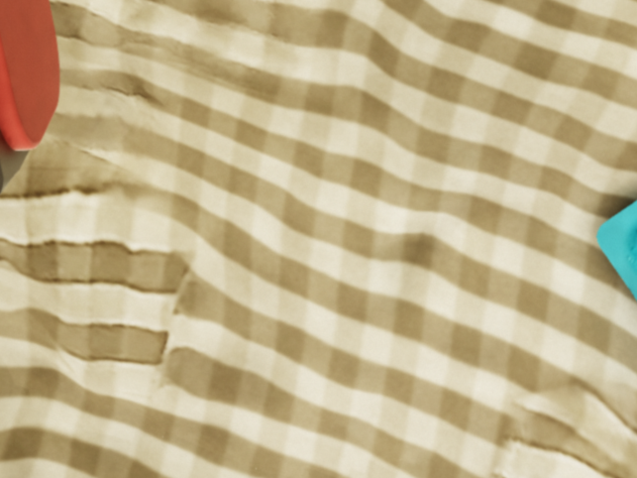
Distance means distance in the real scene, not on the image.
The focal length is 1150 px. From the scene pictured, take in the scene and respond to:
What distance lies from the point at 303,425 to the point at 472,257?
0.219ft

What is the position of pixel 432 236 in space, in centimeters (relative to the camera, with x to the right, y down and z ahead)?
(3.2, -0.1, 32.7)

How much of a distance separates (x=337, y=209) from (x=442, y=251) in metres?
0.035

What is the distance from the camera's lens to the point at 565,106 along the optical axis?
0.318m

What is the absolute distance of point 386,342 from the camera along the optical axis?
314 millimetres

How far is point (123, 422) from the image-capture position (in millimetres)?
326

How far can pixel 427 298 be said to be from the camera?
320 millimetres

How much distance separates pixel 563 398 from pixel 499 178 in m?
0.065

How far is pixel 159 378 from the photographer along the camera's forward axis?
0.314 m

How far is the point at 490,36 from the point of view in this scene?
320 mm

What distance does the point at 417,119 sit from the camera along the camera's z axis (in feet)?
1.036

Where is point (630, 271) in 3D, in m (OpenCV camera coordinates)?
(0.086, 0.009, 0.313)

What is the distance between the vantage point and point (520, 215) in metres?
0.329

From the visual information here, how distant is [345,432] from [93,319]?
75 mm

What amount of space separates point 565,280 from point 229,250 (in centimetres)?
9.6

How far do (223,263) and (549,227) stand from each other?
9.4 centimetres

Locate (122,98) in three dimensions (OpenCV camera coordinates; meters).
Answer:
(-0.055, -0.039, 0.331)

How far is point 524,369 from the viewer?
320 millimetres
